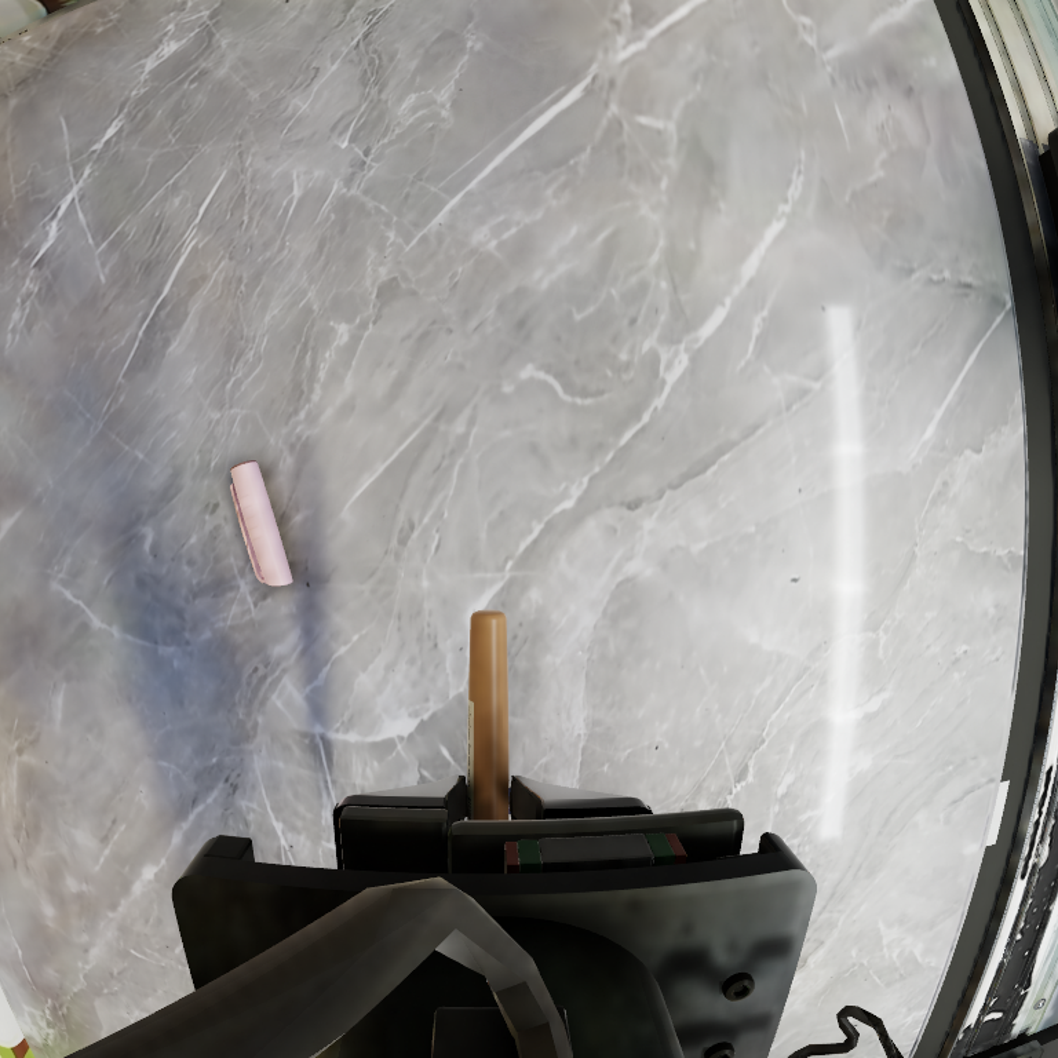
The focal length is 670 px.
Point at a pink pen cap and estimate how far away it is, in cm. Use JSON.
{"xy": [248, 475], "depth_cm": 29.5}
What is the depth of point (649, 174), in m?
0.280
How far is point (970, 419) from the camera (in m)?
0.271
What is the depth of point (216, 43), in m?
0.295
